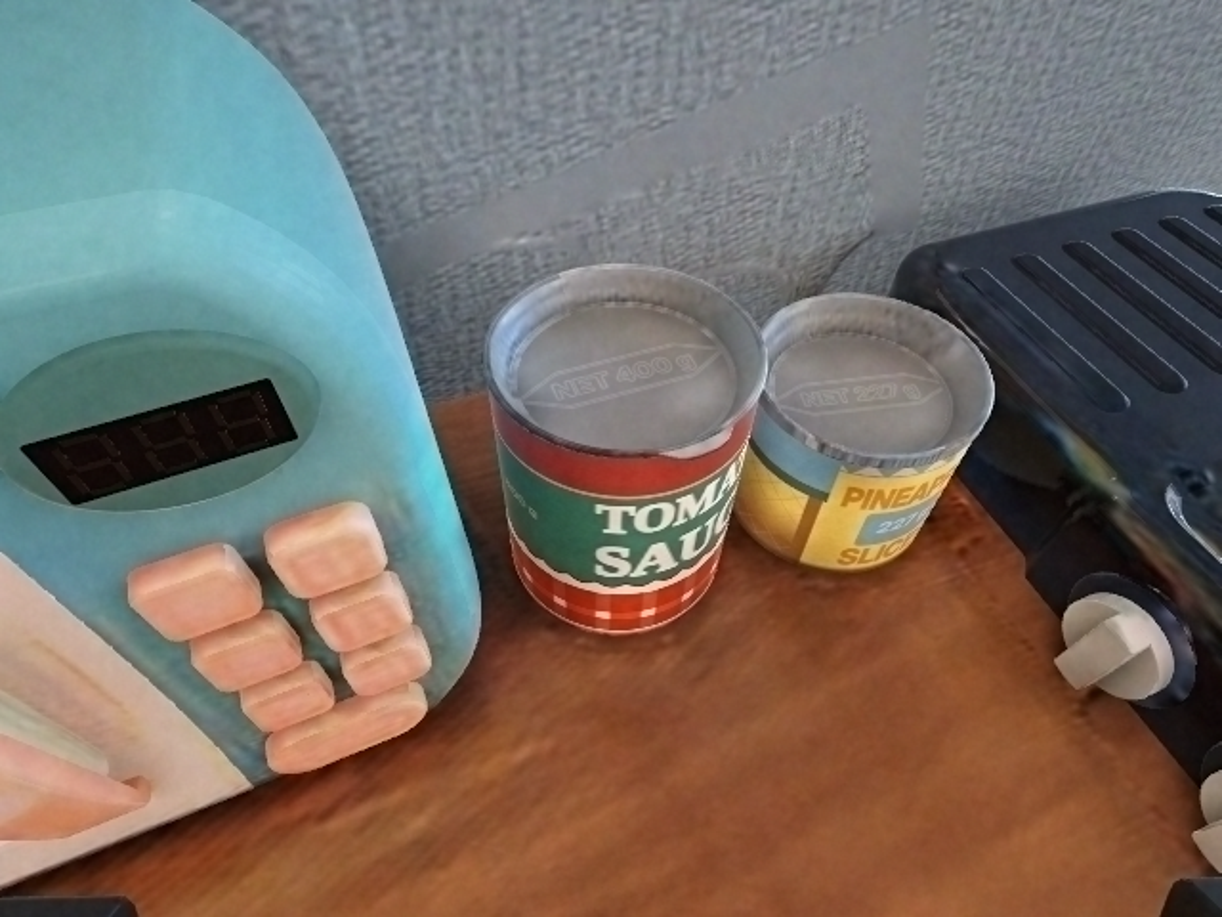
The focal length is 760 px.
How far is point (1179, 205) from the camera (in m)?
0.297
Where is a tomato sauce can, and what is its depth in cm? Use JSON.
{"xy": [596, 526], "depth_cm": 18.0}
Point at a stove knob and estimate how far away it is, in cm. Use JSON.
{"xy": [1108, 623], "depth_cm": 19.5}
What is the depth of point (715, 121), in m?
0.245
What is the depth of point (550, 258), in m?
0.261
